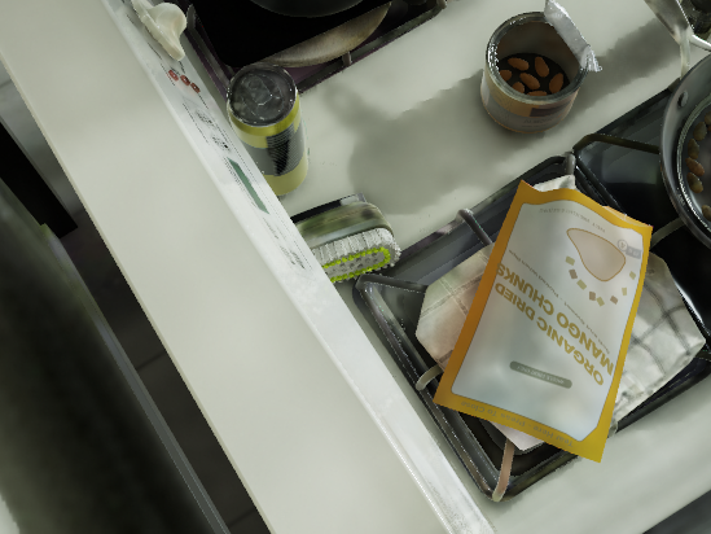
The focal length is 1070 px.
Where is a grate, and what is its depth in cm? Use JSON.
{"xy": [372, 278], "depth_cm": 86.8}
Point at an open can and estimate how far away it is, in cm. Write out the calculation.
Pixel: (557, 43)
Edge pixels: (484, 105), (584, 36)
Apparent span = √((584 − 484)² + (105 − 36)²) = 121 px
True span ≈ 10.0 cm
Distance = focal length × true span / apparent span = 1070 × 10.0 / 121 = 88.4 cm
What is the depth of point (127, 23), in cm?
70.4
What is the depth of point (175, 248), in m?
0.64
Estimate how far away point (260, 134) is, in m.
0.81
